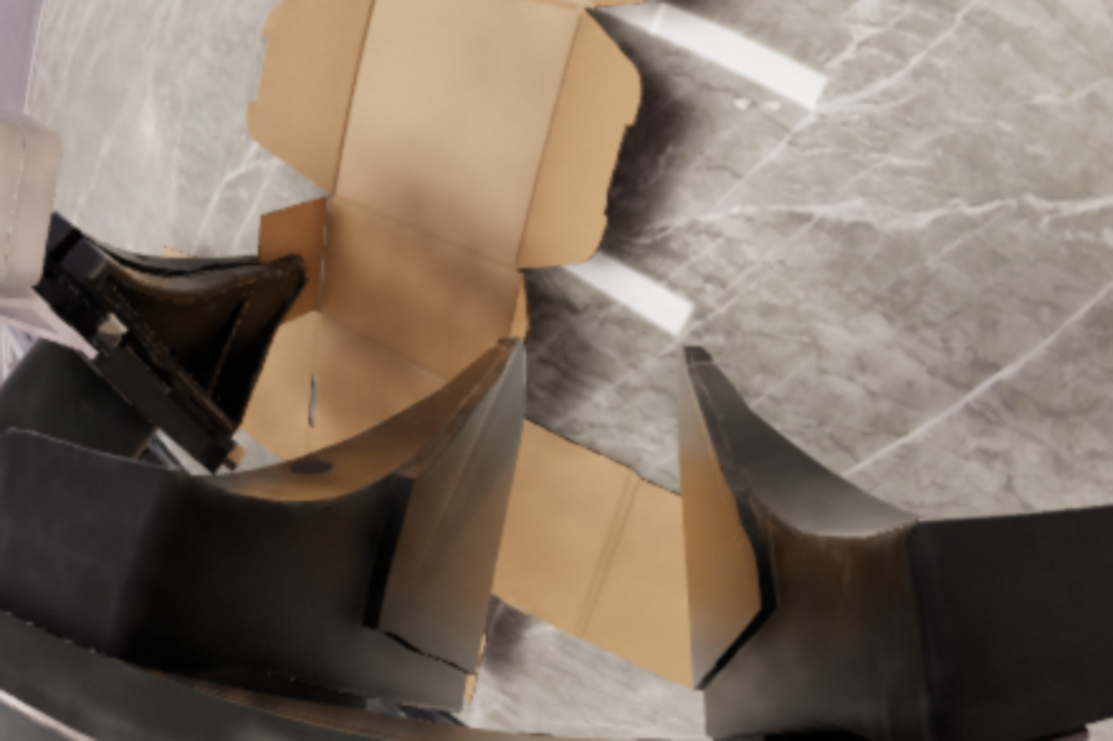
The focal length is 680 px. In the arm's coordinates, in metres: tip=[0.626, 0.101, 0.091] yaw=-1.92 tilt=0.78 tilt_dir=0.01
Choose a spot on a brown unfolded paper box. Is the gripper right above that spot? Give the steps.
Brown unfolded paper box: at (474, 140)
Spot straight below the gripper: (714, 258)
Error right in the picture ≈ -0.093 m
Error up in the picture ≈ 0.040 m
Picture right, in the arm's axes = (cos(yaw), sin(yaw)) = (cos(-1.92), sin(-1.92)) = (-0.342, -0.940)
Picture up, in the arm's axes = (-sin(yaw), cos(yaw)) = (0.940, -0.342)
Move = error right * picture right + error up * picture up = -0.093 * (-0.342, -0.940) + 0.040 * (0.940, -0.342) = (0.069, 0.074) m
New position = tip + move = (0.626, 0.101) + (0.069, 0.074) = (0.695, 0.175) m
Length of the move = sqrt(0.069^2 + 0.074^2) = 0.101 m
Lined up (within 0.02 m)? 0.101 >= 0.02, so no
